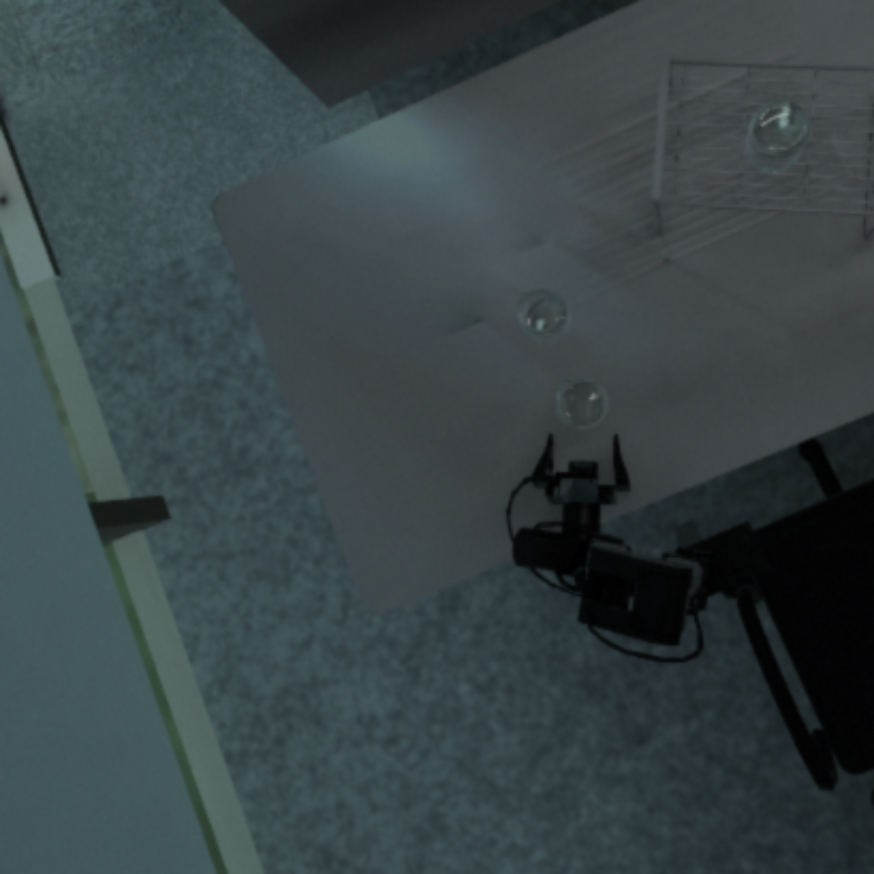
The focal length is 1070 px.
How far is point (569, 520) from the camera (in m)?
1.56
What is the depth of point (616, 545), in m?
1.46
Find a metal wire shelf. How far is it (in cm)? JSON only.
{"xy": [659, 154], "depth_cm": 152.2}
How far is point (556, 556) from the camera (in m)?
1.50
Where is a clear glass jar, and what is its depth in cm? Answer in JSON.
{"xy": [774, 127], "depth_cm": 142.0}
